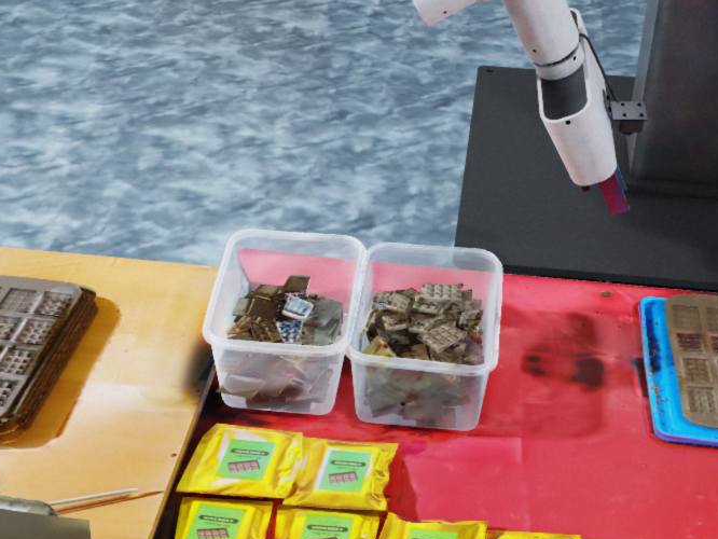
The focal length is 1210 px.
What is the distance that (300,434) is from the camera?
1.072m

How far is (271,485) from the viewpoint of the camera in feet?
3.309

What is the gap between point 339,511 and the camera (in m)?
1.001

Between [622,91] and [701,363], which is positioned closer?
[701,363]

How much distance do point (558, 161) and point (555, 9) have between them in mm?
554

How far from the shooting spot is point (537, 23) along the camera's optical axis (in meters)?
1.077

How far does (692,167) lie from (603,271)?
9.54 inches

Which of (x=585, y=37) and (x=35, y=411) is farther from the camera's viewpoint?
(x=585, y=37)

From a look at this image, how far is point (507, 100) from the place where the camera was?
1770 mm

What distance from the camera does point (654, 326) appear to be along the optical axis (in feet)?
4.060

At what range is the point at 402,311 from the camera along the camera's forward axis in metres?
1.115

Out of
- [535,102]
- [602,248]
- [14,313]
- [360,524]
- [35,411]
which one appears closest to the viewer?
[360,524]

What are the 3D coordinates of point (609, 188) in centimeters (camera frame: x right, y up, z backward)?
(25.4, 8.2, -122.3)

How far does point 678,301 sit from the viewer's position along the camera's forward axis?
1.256 m

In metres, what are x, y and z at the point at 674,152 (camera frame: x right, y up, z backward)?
(0.399, 0.148, -1.525)

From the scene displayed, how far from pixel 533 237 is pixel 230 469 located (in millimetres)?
571

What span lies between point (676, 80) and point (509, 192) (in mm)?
245
